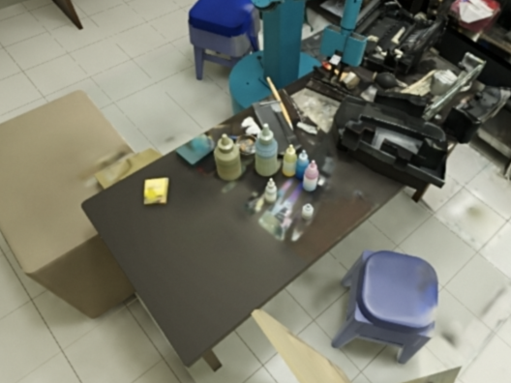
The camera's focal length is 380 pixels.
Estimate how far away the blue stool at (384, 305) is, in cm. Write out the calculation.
True size ≈ 32.0 cm
Opposite edges: (348, 300), (437, 313)
Size in pixels = √((437 - 348)² + (313 - 300)²) = 90 px
Distance from the camera = focal length × true size / size in pixels = 380 × 32.0 / 90 = 135.1 cm
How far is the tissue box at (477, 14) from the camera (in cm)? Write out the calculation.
True size ≈ 21.8 cm
Opposite edges: (454, 1), (493, 23)
Size in pixels = √((493 - 454)² + (23 - 1)²) = 45 px
Distance from the camera = focal length × true size / size in pixels = 380 × 21.8 / 45 = 184.1 cm
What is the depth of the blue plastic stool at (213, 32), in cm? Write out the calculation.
True size ≈ 42.6 cm
Opposite edges: (188, 37), (260, 24)
Size in pixels = √((260 - 188)² + (37 - 24)²) = 73 px
Distance from the camera = focal length × true size / size in pixels = 380 × 42.6 / 73 = 221.8 cm
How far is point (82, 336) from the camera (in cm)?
160.0
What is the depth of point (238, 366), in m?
1.578
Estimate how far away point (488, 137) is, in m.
2.115
